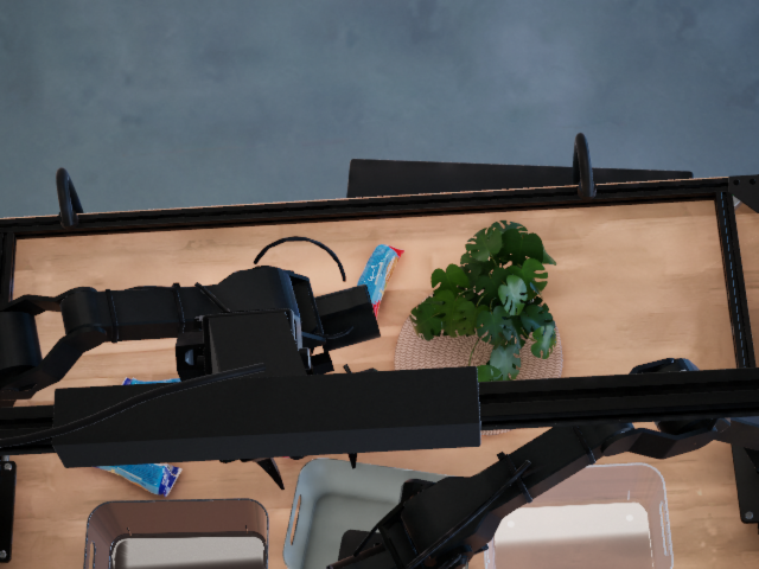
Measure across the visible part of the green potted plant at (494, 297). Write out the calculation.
Actual size ≈ 14.9 cm
Edge pixels: (449, 264), (556, 343)
Size in pixels = √((556 − 449)² + (343 − 264)²) = 133 px
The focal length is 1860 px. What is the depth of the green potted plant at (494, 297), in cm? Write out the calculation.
Distance from the camera = focal length × actual size / size in pixels = 1860 × 14.9 / 133 = 208.4 cm
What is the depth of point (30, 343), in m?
1.762
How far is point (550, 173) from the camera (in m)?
2.689
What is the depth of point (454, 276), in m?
2.093
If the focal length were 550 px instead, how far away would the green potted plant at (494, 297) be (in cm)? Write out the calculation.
Distance from the camera = focal length × actual size / size in pixels = 550 × 14.9 / 133 = 61.6 cm
